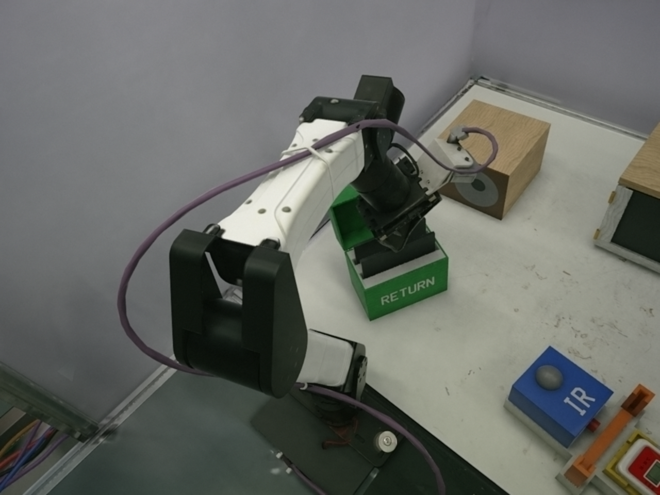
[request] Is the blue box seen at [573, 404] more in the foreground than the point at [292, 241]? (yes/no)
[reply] no
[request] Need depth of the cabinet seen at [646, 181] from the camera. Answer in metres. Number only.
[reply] 0.696
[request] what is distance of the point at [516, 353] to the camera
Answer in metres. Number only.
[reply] 0.741
